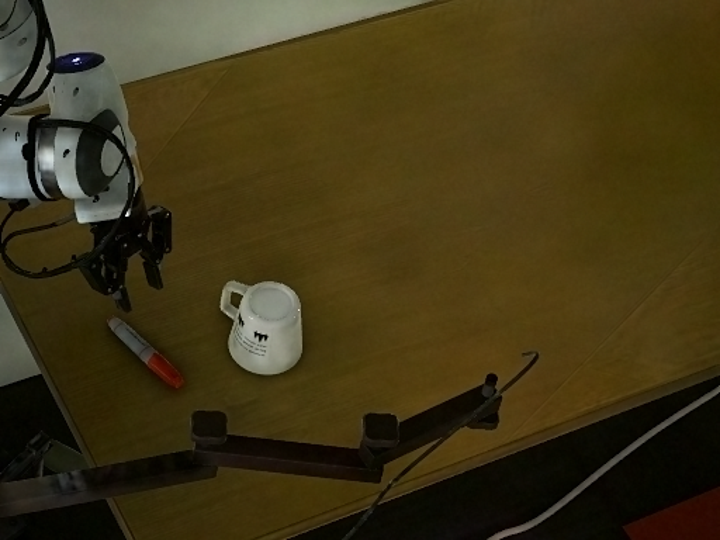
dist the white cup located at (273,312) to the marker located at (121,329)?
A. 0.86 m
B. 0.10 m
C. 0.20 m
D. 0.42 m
C
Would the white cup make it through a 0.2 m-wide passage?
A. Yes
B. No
A
